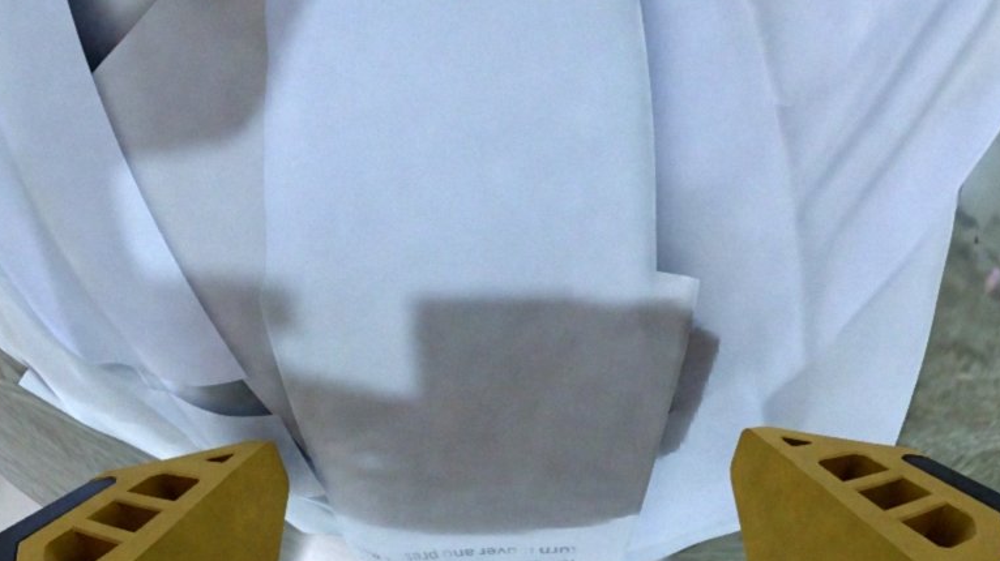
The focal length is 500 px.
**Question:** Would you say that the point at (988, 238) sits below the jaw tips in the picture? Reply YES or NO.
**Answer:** NO

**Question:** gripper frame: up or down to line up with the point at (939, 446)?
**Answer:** Down

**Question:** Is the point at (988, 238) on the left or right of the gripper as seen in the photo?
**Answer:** Right

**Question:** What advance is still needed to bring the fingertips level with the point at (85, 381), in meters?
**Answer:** 0.021 meters

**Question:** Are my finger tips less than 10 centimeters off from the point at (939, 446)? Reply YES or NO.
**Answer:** NO

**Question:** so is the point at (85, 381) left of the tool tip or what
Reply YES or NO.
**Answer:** YES

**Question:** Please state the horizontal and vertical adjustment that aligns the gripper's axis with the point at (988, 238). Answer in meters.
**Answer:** Right 0.136 meters / up 0.044 meters

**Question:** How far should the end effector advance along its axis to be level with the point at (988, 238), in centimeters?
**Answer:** 1.9 centimeters

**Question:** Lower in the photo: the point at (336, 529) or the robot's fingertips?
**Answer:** The point at (336, 529)

